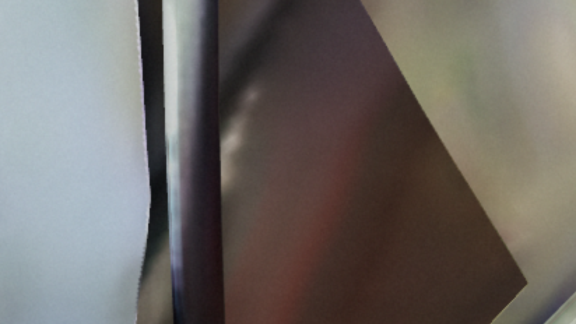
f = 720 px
Query: Now find how far the surface at <397, 275> is from the surface at <305, 7>. No need to be exact.
Result: approximately 6 centimeters
Query: How far is the surface at <125, 141> from me, looking through this camera? No need to be exact.
Result: approximately 13 centimeters
Query: How far is the surface at <278, 212> from me, looking through this camera? No need to be exact.
Result: approximately 15 centimeters
Query: How far away from the viewer does the surface at <397, 275> sit? No need to be exact.
Result: approximately 15 centimeters
Query: depth from camera for the surface at <9, 169>
No need to be exact.
Result: approximately 12 centimeters
Query: Determine whether the surface at <305, 7> is located at a distance greater than 6 centimeters from the camera. Reply YES or NO.
Result: YES
Query: How far is the surface at <80, 137> from where the picture was taken? No need to be exact.
Result: approximately 13 centimeters
